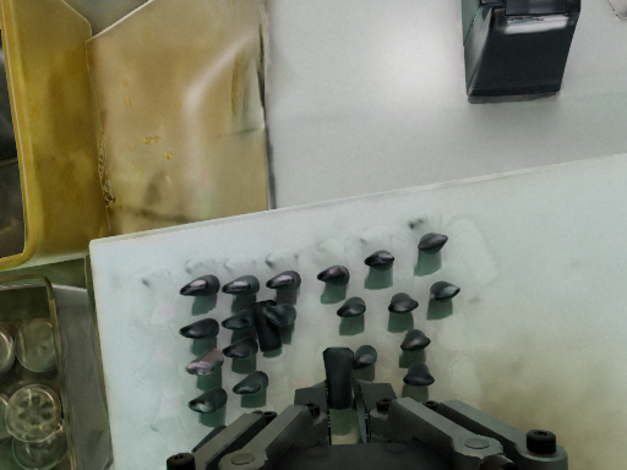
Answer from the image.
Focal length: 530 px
Q: I need to know if the round patterned disc seen at x=32, y=411 is closer than 10in to the camera. True or false?
A: false
Q: Work out whether the surface at x=443, y=387 or the surface at x=18, y=469 is the more distant one. Answer in a sentence.
A: The farther one is the surface at x=18, y=469.
Q: What's the distance to the surface at x=450, y=362 from the camera position? Answer in a sentence.
A: That's 10.1in.
Q: Is the surface at x=468, y=235 out past 7in from the camera? True or false?
A: true
Q: what is distance between the surface at x=174, y=306 and the round patterned disc seen at x=32, y=411
Tell me briefly.
A: Looks like 6.5in.
Q: Let me know the depth of the surface at x=61, y=127. Answer in a sentence.
A: It's about 14.0in away.
Q: Is the surface at x=398, y=301 nearer to the point the photo was taken from than the surface at x=174, y=306? True or false?
A: true
Q: So how far is the surface at x=443, y=387 from the surface at x=450, y=362? Tell me briefly.
A: 0.5in or so.
